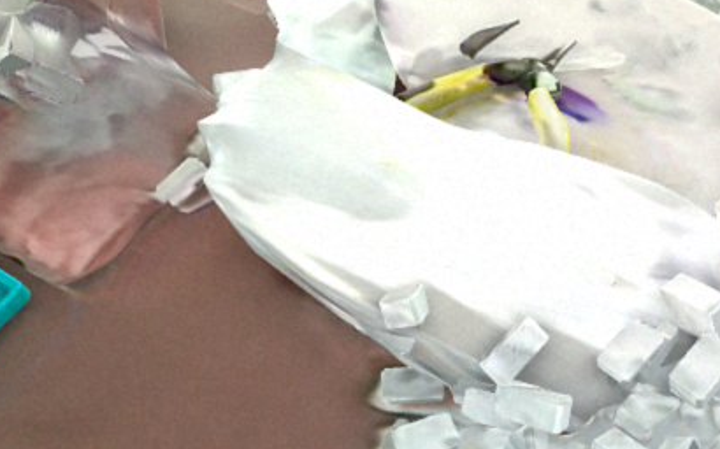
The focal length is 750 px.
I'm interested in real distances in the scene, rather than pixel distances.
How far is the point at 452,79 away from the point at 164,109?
15.3cm

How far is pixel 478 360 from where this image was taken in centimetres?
30.5

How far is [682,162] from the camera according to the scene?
0.358 metres

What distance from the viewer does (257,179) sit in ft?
1.002

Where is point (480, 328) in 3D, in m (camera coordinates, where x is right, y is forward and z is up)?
(0.049, 0.303, -0.042)

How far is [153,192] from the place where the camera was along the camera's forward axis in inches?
15.00

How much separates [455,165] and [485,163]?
13 millimetres

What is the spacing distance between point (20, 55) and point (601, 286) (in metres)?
0.304

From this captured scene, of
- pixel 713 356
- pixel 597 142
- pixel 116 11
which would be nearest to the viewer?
pixel 713 356

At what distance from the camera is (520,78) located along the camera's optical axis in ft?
1.210

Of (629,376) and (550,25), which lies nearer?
(629,376)

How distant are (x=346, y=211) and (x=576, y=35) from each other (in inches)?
7.17

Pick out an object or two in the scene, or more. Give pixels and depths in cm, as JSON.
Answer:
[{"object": "pink sheet", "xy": [95, 179], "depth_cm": 38.1}]

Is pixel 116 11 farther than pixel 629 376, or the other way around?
pixel 116 11

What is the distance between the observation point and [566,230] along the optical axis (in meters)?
0.312

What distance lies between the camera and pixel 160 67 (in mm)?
404

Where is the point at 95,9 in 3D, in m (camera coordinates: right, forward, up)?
(-0.139, 0.397, 0.114)

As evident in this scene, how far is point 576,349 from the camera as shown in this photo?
0.992 ft
